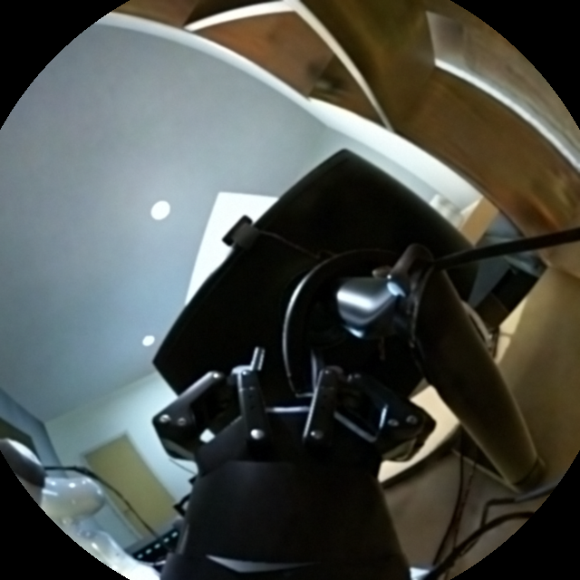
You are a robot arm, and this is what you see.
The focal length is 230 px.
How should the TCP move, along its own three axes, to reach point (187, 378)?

198 mm left, then 156 mm down, then 175 mm forward

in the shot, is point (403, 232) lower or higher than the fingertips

Higher

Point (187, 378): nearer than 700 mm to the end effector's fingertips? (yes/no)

Yes

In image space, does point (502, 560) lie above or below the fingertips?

Below

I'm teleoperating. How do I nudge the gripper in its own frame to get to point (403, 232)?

196 mm right, then 116 mm up, then 194 mm forward

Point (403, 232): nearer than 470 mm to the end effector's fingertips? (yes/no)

Yes

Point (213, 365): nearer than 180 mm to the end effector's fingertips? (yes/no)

No

